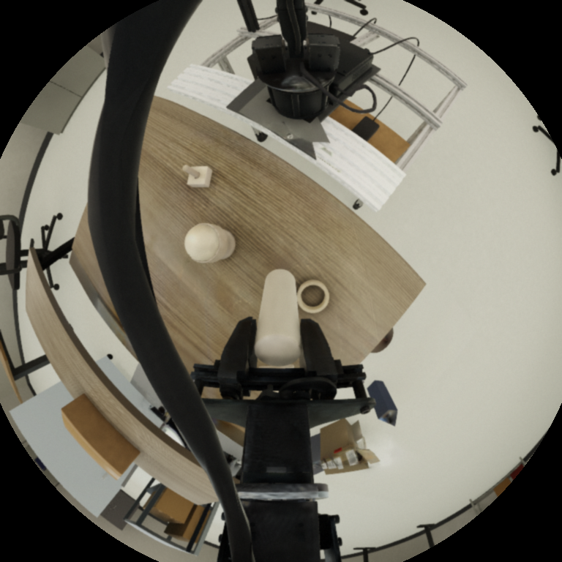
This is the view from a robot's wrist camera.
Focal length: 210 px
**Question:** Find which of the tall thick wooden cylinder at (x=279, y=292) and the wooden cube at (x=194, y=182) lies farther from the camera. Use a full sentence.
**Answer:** Of the tall thick wooden cylinder at (x=279, y=292) and the wooden cube at (x=194, y=182), the more distant from the viewpoint is the wooden cube.

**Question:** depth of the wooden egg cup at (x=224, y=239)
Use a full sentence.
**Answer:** From where the picture was taken, the wooden egg cup at (x=224, y=239) is about 23.7 cm away.

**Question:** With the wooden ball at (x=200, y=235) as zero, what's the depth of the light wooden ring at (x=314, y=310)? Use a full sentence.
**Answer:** Seen from the camera, the light wooden ring at (x=314, y=310) lies further off than the wooden ball at (x=200, y=235) by about 5.6 cm.

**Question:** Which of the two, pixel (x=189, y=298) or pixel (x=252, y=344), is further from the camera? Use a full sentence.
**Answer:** Looking at pixel (x=189, y=298) and pixel (x=252, y=344), the one further back is pixel (x=189, y=298).

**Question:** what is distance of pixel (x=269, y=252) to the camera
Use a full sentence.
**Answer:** Looking through the camera, pixel (x=269, y=252) is about 28.0 cm away.

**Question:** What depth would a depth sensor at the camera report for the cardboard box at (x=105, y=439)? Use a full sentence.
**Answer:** As far as I can tell, the cardboard box at (x=105, y=439) is 18.9 cm from the camera.

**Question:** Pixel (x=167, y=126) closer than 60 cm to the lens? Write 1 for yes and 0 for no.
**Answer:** 1

